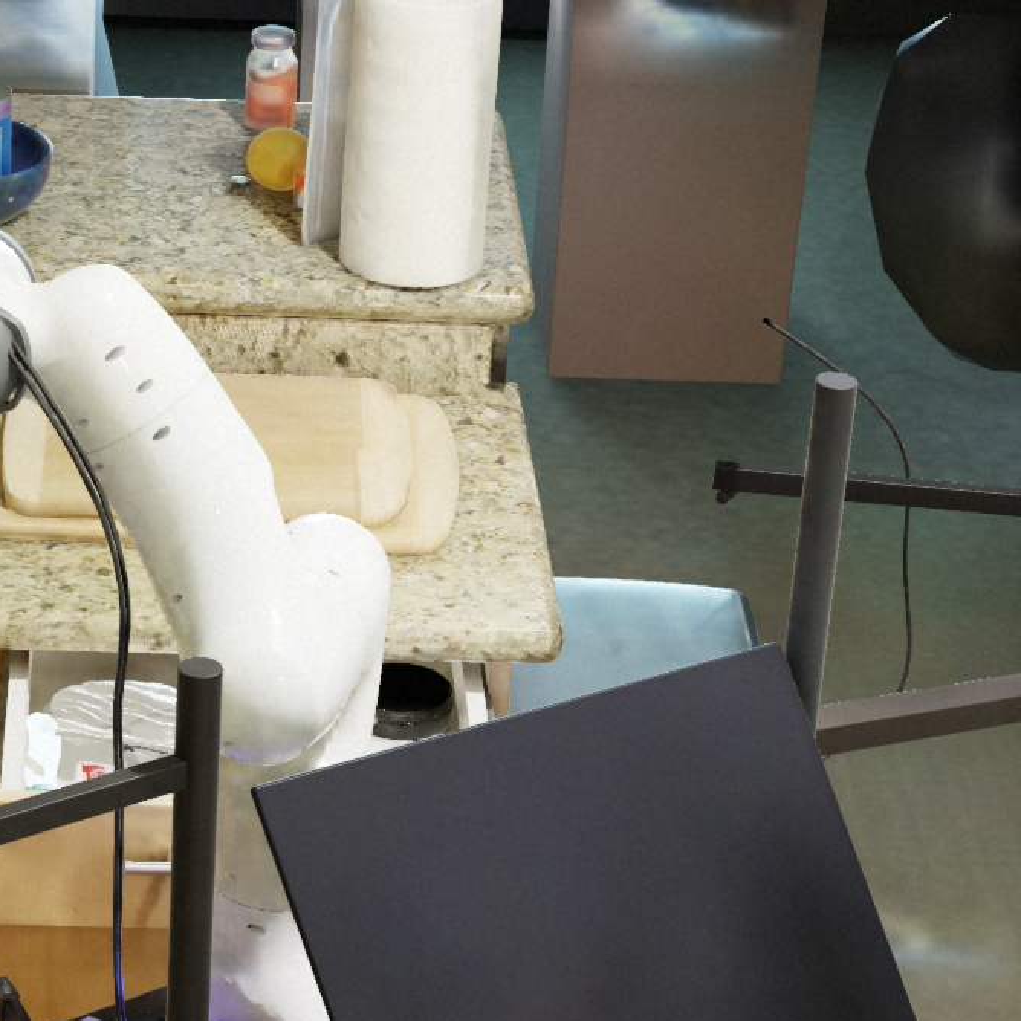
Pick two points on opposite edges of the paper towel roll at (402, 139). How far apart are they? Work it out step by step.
Physical span ≈ 17.9 cm
Edges: (308, 132), (490, 146)
Span in the image = √((490 − 308)² + (146 − 132)²) = 183 px
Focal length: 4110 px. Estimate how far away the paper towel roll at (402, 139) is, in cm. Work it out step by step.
Depth = focal length × physical span ÷ span in the image = 4110 × 17.9 ÷ 183 = 402.0 cm
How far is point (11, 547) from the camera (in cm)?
361.3
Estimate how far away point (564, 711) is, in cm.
272.6
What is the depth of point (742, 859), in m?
2.75
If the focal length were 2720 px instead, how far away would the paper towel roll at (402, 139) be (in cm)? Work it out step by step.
Depth = focal length × physical span ÷ span in the image = 2720 × 17.9 ÷ 183 = 266.1 cm
